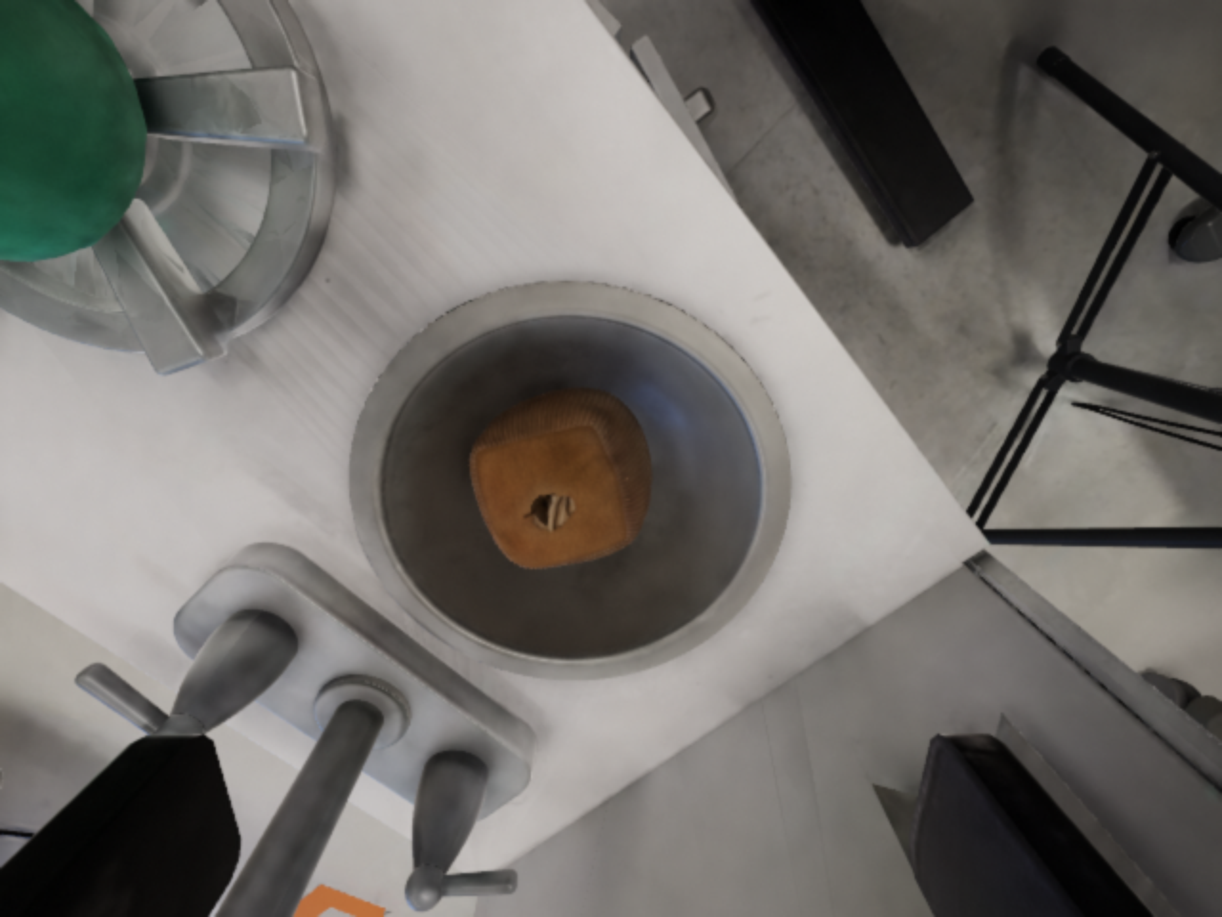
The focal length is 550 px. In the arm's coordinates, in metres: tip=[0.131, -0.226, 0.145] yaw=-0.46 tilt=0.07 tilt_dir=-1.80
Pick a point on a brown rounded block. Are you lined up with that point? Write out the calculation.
Brown rounded block: pixel (569, 474)
Spot straight below the gripper: (590, 417)
Offset right in the picture ≈ -0.008 m
Offset up in the picture ≈ -0.020 m
Picture right, in the arm's axes = (cos(yaw), sin(yaw)) = (cos(-0.46), sin(-0.46)) = (0.896, -0.444)
Picture up, in the arm's axes = (-sin(yaw), cos(yaw)) = (0.444, 0.896)
Move = offset right × picture right + offset up × picture up = -0.008 × (0.896, -0.444) + (-0.020) × (0.444, 0.896) = (-0.016, -0.014) m
Goal = tip + move = (0.131, -0.226) + (-0.016, -0.014) = (0.115, -0.240) m
Distance to move = √((-0.016)² + (-0.014)²) = 0.021 m
Lined up (within 0.02 m)? 0.021 ≥ 0.02, so no
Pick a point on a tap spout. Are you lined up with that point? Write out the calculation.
Tap spout: pixel (266, 866)
Spot straight below the gripper: (590, 417)
Offset right in the picture ≈ -0.095 m
Offset up in the picture ≈ -0.106 m
Picture right, in the arm's axes = (cos(yaw), sin(yaw)) = (cos(-0.46), sin(-0.46)) = (0.896, -0.444)
Picture up, in the arm's axes = (-sin(yaw), cos(yaw)) = (0.444, 0.896)
Move = offset right × picture right + offset up × picture up = -0.095 × (0.896, -0.444) + (-0.106) × (0.444, 0.896) = (-0.132, -0.053) m
Goal = tip + move = (0.131, -0.226) + (-0.132, -0.053) = (-0.001, -0.279) m
Distance to move = √((-0.132)² + (-0.053)²) = 0.142 m
Lined up (within 0.02 m)? 0.142 ≥ 0.02, so no
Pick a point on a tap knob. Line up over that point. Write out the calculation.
Tap knob: pixel (256, 640)
Spot straight below the gripper: (590, 417)
Offset right in the picture ≈ -0.120 m
Offset up in the picture ≈ -0.068 m
Picture right, in the arm's axes = (cos(yaw), sin(yaw)) = (cos(-0.46), sin(-0.46)) = (0.896, -0.444)
Picture up, in the arm's axes = (-sin(yaw), cos(yaw)) = (0.444, 0.896)
Move = offset right × picture right + offset up × picture up = -0.120 × (0.896, -0.444) + (-0.068) × (0.444, 0.896) = (-0.138, -0.008) m
Goal = tip + move = (0.131, -0.226) + (-0.138, -0.008) = (-0.007, -0.234) m
Distance to move = √((-0.138)² + (-0.008)²) = 0.138 m
Lined up to begin with (within 0.02 m)? 0.138 ≥ 0.02, so no
